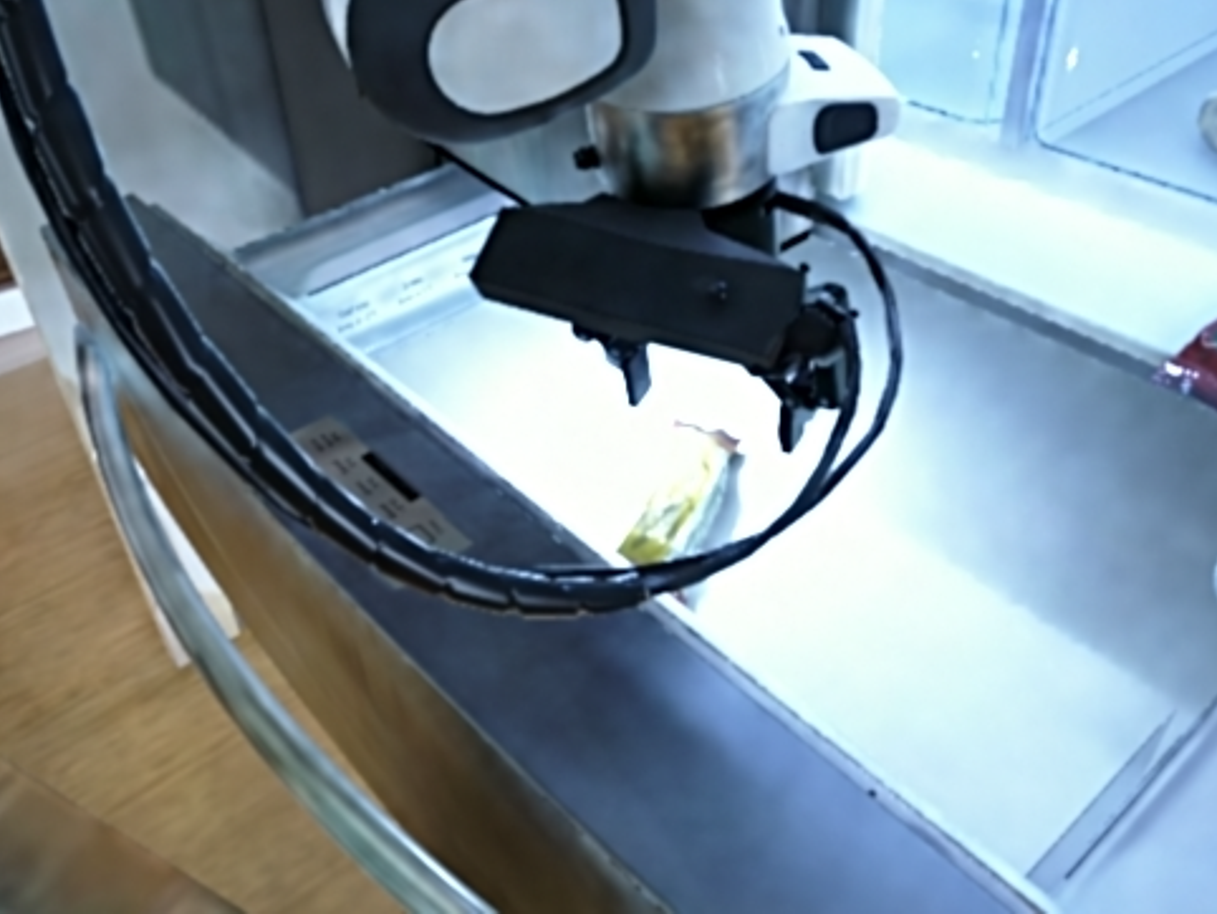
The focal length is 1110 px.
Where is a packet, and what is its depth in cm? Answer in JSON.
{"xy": [690, 486], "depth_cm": 76.5}
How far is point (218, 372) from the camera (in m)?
0.257
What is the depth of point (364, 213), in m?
0.992
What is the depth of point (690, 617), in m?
0.615
